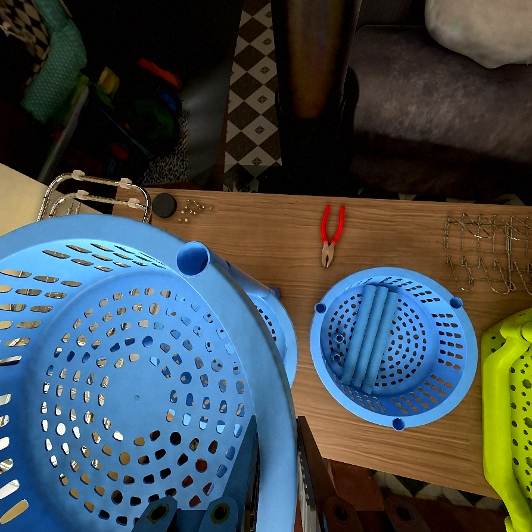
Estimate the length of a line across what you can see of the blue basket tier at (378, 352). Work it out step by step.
Real size ≈ 29.1 cm
Opposite edges: (319, 376), (468, 317)
Apparent size = √((468 − 319)² + (376 − 317)²) = 160 px
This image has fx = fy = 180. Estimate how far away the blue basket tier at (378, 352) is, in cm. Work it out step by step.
Depth = focal length × real size ÷ apparent size = 180 × 29.1 ÷ 160 = 32.7 cm
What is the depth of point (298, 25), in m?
0.26
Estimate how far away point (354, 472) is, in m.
0.95
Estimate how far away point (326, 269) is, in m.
0.43
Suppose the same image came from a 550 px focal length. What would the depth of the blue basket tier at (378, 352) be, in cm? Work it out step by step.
Depth = focal length × real size ÷ apparent size = 550 × 29.1 ÷ 160 = 100.0 cm
